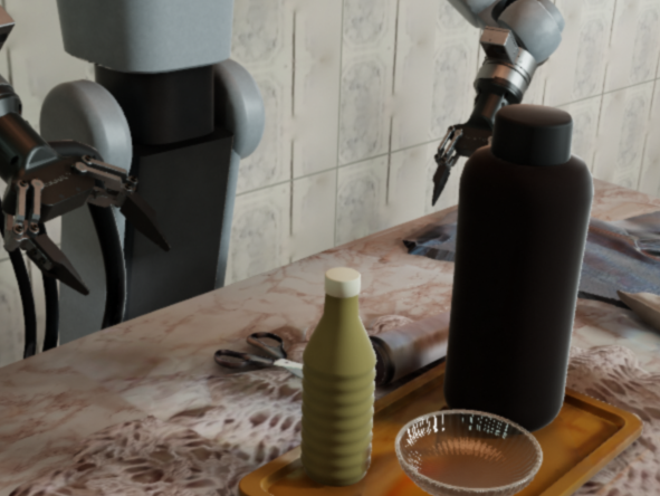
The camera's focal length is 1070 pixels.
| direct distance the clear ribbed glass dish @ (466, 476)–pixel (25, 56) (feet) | 3.8 |
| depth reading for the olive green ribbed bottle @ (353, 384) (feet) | 2.7 |
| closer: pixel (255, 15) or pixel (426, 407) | pixel (426, 407) |
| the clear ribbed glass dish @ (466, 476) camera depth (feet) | 2.9 |
